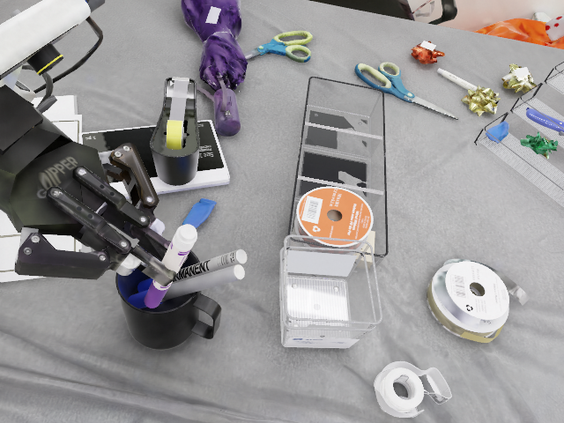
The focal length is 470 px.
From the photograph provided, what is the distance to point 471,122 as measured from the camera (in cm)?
85.7

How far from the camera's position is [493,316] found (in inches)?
22.45

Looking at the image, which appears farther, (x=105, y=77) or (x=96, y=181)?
(x=105, y=77)

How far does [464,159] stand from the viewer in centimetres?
79.1

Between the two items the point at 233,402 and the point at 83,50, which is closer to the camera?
the point at 233,402

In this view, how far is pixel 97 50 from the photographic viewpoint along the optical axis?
827 millimetres

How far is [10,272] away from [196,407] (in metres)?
0.27

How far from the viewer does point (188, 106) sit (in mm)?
683

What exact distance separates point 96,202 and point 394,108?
62.4 centimetres

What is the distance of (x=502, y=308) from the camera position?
579 mm

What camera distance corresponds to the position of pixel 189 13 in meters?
0.86

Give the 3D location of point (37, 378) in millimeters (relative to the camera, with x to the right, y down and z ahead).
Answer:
(-249, 170, 484)

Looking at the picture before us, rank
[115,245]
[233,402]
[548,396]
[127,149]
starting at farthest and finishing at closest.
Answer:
[548,396], [233,402], [127,149], [115,245]

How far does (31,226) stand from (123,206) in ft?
0.21

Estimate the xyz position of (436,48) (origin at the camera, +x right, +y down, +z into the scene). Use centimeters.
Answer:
(32.3, -34.2, 99.2)

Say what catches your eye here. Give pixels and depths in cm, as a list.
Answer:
- empty clear container [324, 285]: 57.6 cm
- white marker [181, 247]: 33.4 cm
- clear bin [341, 340]: 52.1 cm
- black tape dispenser [169, 166]: 60.6 cm
- purple umbrella [218, 30]: 84.2 cm

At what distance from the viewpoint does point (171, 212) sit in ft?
2.10

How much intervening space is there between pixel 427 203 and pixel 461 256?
0.10 metres
